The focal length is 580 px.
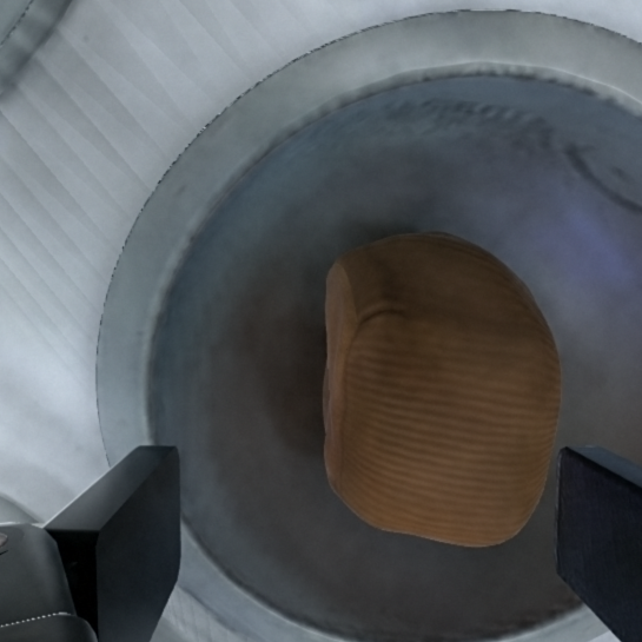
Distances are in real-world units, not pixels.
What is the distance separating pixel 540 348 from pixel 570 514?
4.9 cm

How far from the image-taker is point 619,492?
78 mm

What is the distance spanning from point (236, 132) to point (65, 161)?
0.118 ft

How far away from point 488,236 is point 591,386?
0.057 meters

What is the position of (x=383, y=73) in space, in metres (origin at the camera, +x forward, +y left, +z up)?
(0.115, -0.012, 0.048)

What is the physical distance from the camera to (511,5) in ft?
0.384

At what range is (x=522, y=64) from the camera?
4.60 inches

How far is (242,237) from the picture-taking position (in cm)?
15.4

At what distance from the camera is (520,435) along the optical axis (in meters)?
0.130

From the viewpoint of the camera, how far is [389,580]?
173 mm

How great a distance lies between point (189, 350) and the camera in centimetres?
15.3

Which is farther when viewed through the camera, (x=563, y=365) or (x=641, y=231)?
(x=563, y=365)

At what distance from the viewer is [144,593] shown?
73mm

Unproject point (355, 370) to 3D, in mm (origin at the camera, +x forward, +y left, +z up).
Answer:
(129, -8, -11)

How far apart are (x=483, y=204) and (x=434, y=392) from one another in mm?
74

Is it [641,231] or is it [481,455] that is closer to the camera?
[481,455]
